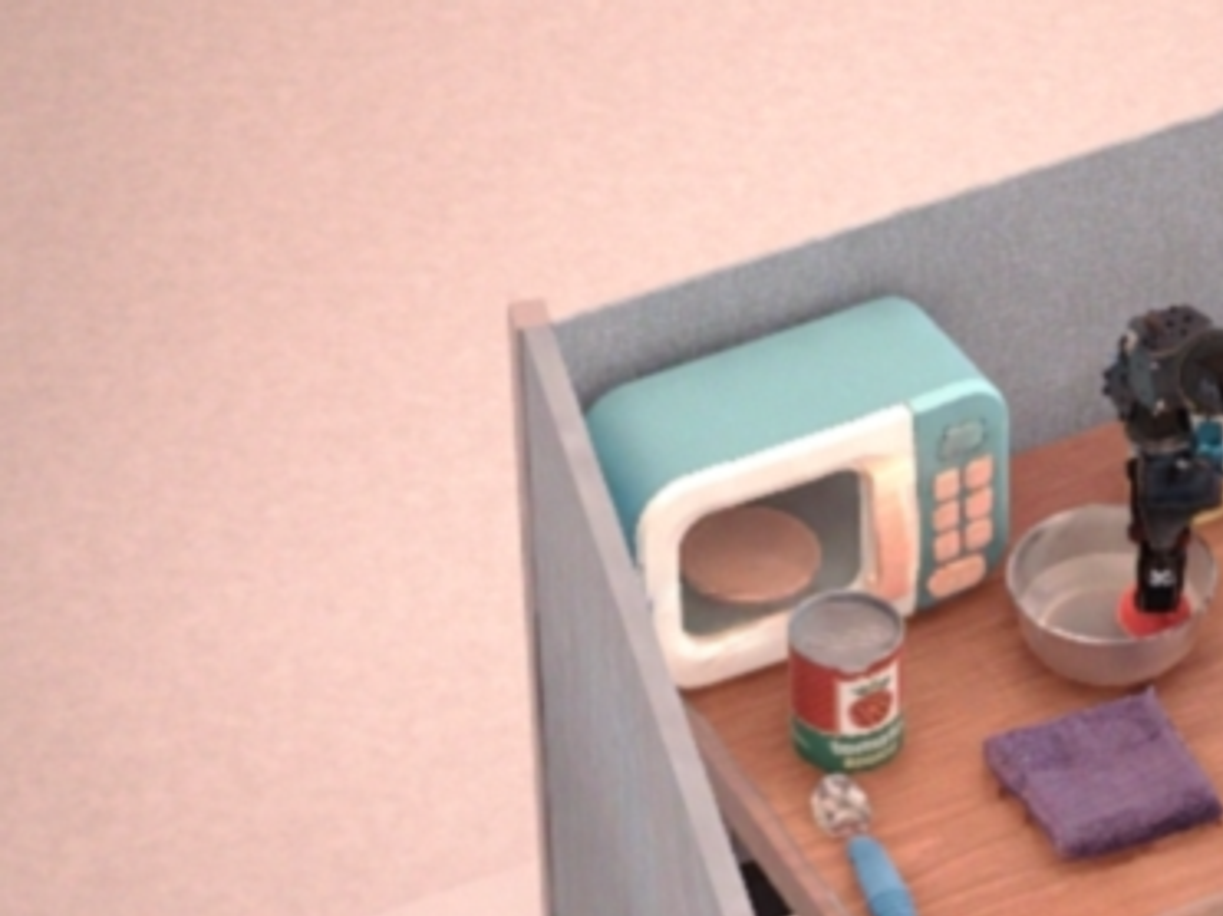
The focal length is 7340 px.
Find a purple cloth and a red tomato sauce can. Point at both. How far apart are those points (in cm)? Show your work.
Purple cloth: at (1115, 749), depth: about 412.3 cm
Red tomato sauce can: at (865, 706), depth: about 410.2 cm
Difference across the image: about 14.2 cm
Depth difference = 412.3 - 410.2 = 2.1 cm
Straight-line distance = sqrt(difference across the image^2 + depth difference^2) = sqrt(14.2^2 + 2.1^2) = 14.4 cm
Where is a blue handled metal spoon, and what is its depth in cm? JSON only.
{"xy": [832, 802], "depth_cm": 411.1}
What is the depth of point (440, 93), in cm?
579.1
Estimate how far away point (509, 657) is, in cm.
528.8
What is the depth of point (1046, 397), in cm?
434.2
